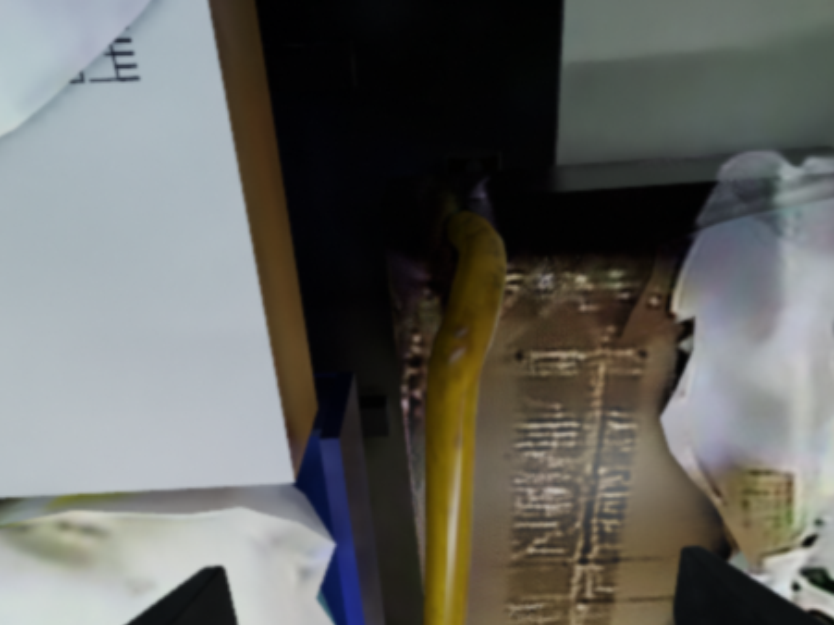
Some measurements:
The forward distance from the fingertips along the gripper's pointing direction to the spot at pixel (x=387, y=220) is 0.346m.
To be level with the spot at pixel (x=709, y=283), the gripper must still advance 0.333m.
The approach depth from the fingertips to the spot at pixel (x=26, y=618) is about 0.122m.
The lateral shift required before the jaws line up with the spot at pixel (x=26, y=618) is 0.159m left.
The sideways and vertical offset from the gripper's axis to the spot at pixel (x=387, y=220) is 0.032m left and 0.033m down.
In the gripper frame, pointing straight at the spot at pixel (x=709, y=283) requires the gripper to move down.
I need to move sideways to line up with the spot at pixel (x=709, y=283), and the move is 0.163m right.
